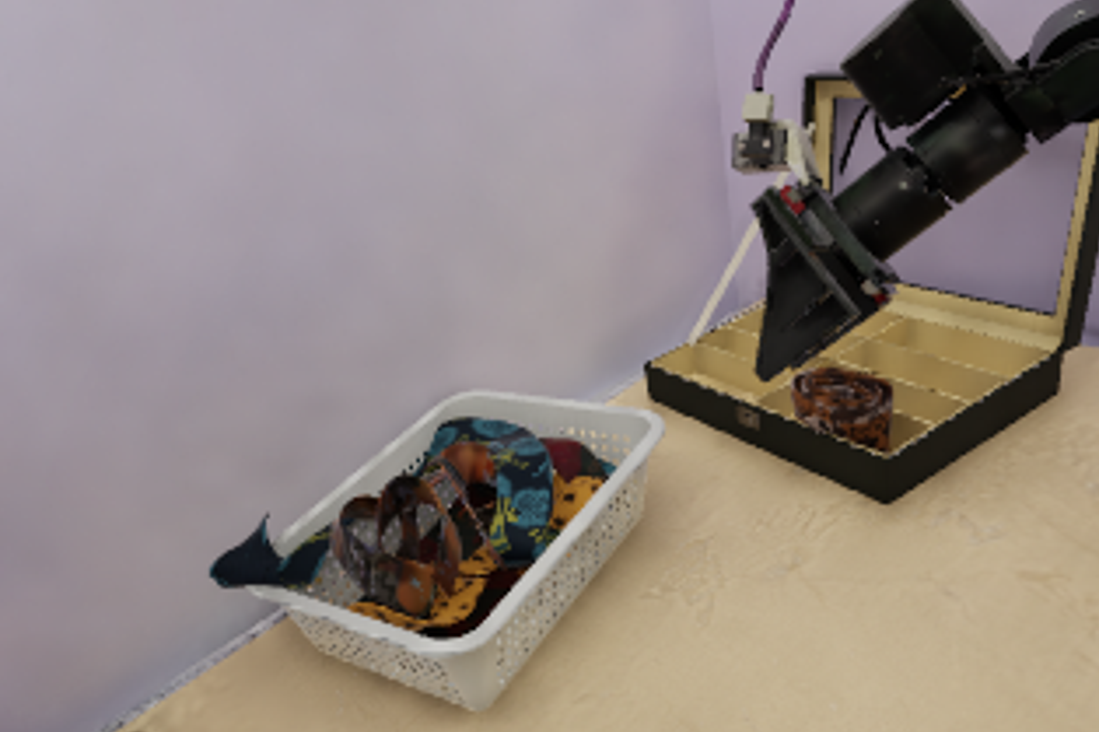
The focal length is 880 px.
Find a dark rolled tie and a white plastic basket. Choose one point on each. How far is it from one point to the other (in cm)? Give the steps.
Dark rolled tie: at (841, 415), depth ≈ 80.9 cm
White plastic basket: at (470, 677), depth ≈ 66.9 cm
Offset across the image ≈ 39.8 cm
Depth offset = 80.9 − 66.9 = 14.0 cm
Straight-line distance = √(offset across the image² + depth offset²) = √(39.8² + 14.0²) = 42.2 cm
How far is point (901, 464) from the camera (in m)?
0.789
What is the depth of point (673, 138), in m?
1.096
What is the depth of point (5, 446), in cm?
70.9
